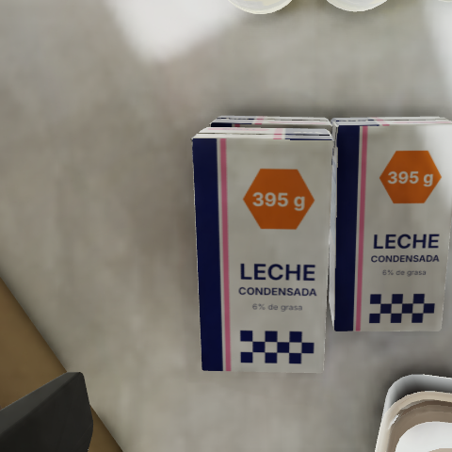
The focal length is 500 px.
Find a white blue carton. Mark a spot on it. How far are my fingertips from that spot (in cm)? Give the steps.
Where the fingertips would meet: at (352, 398), depth ≈ 9.4 cm
White blue carton: at (264, 330), depth ≈ 24.5 cm
Ahead = object depth − fingertip depth = 24.5 − 9.4 = 15.1 cm
Right of the fingertips ≈ -2.2 cm
Down from the fingertips ≈ 1.9 cm
Total distance = √(ahead² + right² + down²) = √(15.1² + (-2.2)² + 1.9²) = 15.4 cm
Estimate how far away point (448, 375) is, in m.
0.341
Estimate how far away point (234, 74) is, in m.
0.283
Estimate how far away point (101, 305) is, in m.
0.328
